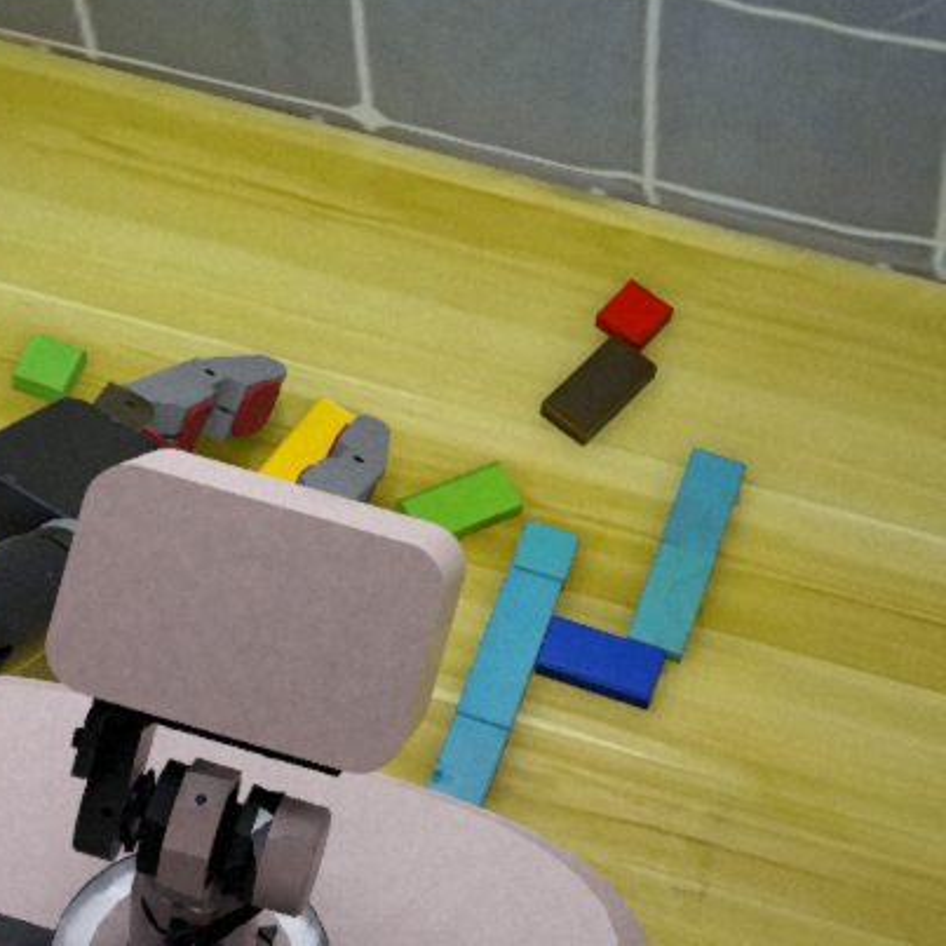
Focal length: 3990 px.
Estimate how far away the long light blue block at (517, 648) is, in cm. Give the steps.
Physical size ≈ 2.8 cm
Opposite edges: (483, 636), (537, 656)
Apparent size = √((537 − 483)² + (656 − 636)²) = 58 px
Depth = focal length × physical size / apparent size = 3990 × 2.8 / 58 = 192.6 cm
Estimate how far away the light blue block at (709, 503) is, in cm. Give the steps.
Physical size ≈ 2.9 cm
Opposite edges: (678, 492), (732, 511)
Apparent size = √((732 − 678)² + (511 − 492)²) = 57 px
Depth = focal length × physical size / apparent size = 3990 × 2.9 / 57 = 203.0 cm
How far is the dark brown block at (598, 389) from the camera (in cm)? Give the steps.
Physical size ≈ 3.2 cm
Opposite edges: (577, 368), (619, 410)
Apparent size = √((619 − 577)² + (410 − 368)²) = 59 px
Depth = focal length × physical size / apparent size = 3990 × 3.2 / 59 = 216.4 cm
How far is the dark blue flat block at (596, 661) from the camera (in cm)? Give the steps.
Physical size ≈ 5.9 cm
Opposite edges: (542, 643), (657, 681)
Apparent size = √((657 − 542)² + (681 − 643)²) = 121 px
Depth = focal length × physical size / apparent size = 3990 × 5.9 / 121 = 194.6 cm
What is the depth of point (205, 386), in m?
1.96
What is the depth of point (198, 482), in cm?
114.7
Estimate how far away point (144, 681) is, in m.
1.15
